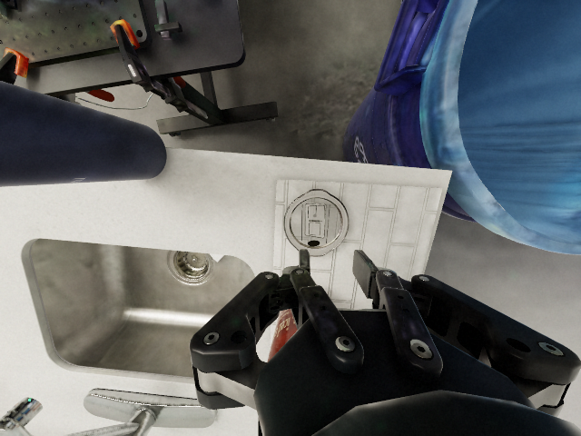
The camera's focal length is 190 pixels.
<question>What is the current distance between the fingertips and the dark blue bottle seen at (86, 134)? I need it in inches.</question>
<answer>9.0 in from the fingertips.</answer>
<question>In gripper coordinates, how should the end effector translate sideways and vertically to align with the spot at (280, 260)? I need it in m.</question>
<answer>It's 0.051 m left and 0.055 m down in the gripper's frame.</answer>
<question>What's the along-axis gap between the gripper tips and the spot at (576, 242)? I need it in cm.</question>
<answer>Looks like 14.6 cm.</answer>
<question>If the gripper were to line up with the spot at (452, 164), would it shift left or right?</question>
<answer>Right, no doubt.</answer>
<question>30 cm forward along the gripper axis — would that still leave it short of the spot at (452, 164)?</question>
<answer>no</answer>
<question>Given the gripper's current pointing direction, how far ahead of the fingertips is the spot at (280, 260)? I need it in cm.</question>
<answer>Roughly 10.9 cm ahead of the tips.</answer>
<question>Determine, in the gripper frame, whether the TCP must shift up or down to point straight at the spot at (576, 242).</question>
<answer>To aim directly at the spot at (576, 242), the end effector must shift, in its own frame, down.</answer>
